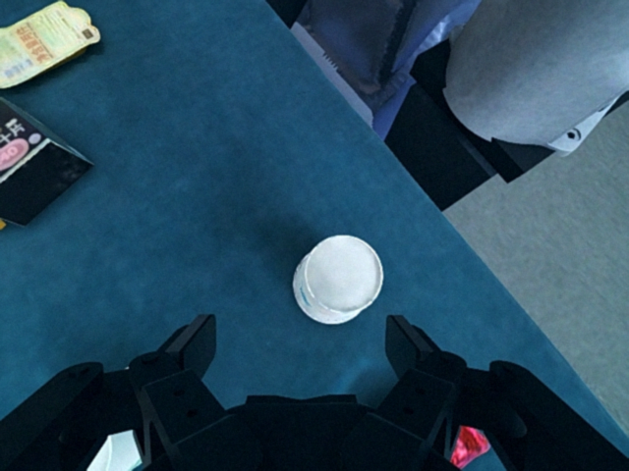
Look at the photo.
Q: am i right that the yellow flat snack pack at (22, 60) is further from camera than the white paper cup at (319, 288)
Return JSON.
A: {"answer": true}
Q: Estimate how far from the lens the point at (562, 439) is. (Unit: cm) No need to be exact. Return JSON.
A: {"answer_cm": 7}
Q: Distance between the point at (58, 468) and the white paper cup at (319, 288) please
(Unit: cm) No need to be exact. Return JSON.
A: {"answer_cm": 14}
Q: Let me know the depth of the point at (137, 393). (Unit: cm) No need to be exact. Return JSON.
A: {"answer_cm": 8}
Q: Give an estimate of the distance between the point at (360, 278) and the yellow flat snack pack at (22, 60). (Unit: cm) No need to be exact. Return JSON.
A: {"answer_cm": 41}
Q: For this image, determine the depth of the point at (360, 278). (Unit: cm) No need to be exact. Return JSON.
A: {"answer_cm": 19}
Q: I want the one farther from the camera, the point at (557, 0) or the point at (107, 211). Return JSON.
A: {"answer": "point at (107, 211)"}
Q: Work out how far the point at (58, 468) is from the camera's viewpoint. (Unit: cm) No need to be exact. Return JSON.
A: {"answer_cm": 7}
